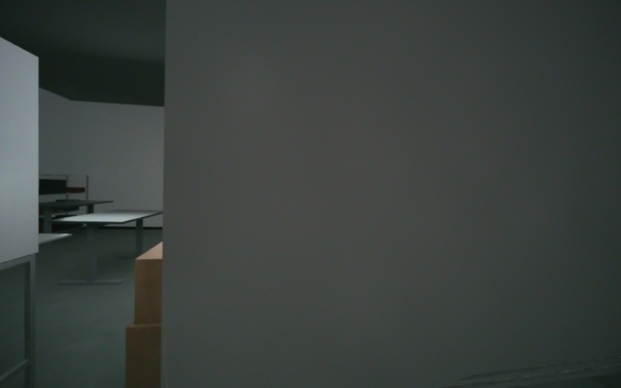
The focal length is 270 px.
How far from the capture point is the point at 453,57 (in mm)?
525

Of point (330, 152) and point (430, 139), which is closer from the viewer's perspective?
point (330, 152)

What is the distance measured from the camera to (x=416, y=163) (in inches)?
20.44

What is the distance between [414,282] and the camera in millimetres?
531

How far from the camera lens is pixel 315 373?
50.2 cm

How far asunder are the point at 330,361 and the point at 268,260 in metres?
0.231

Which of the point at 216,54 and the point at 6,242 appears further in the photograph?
the point at 6,242

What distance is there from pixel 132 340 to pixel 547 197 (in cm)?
167.9

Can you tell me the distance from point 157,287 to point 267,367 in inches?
41.97

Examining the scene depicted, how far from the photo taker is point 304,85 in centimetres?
47.3

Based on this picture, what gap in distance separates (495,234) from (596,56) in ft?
1.514

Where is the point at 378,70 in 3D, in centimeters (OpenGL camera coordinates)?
(12.6, 23.0, -49.7)

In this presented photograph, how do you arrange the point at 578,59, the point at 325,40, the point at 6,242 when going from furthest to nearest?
the point at 6,242
the point at 578,59
the point at 325,40

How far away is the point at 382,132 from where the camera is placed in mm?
504

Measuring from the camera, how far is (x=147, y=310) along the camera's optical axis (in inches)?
51.04

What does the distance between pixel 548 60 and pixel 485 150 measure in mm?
244

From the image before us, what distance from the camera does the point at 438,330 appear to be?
1.798 feet

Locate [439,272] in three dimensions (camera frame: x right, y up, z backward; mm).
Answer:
(263, -159, -541)

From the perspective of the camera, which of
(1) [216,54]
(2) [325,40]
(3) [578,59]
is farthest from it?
(3) [578,59]

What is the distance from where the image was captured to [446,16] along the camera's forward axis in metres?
0.519

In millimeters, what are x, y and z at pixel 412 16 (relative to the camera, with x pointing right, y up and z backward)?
(194, 337, -506)

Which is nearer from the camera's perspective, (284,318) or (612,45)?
(284,318)

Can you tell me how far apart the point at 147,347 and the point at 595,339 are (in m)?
1.646
